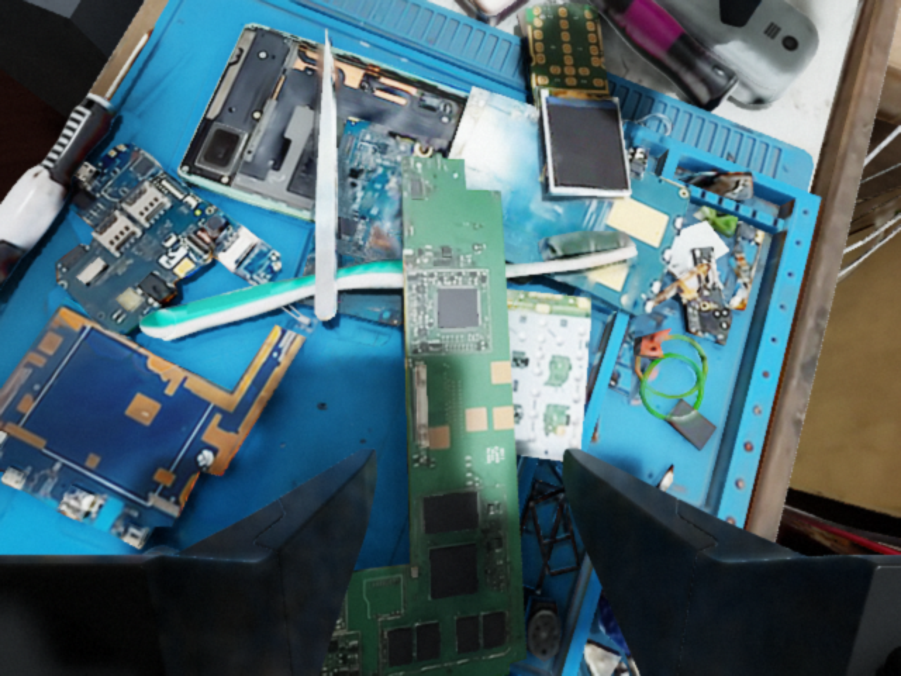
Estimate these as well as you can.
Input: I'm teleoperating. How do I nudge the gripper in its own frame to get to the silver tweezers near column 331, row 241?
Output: 51 mm to the left / 66 mm up / 49 mm forward
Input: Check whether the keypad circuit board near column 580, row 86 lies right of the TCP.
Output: yes
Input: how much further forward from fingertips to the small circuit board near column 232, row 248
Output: 60 mm
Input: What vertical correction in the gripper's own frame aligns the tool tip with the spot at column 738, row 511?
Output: 41 mm down
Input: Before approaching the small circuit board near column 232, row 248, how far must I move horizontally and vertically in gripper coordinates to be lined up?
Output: 96 mm to the left / 64 mm up
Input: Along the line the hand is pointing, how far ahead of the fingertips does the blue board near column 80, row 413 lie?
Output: 36 mm
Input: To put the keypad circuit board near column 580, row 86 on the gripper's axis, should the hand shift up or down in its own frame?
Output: up
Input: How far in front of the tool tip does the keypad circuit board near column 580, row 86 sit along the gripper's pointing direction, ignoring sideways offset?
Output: 93 mm
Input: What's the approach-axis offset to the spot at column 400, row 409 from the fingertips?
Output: 47 mm
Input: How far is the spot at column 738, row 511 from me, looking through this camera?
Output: 152 mm
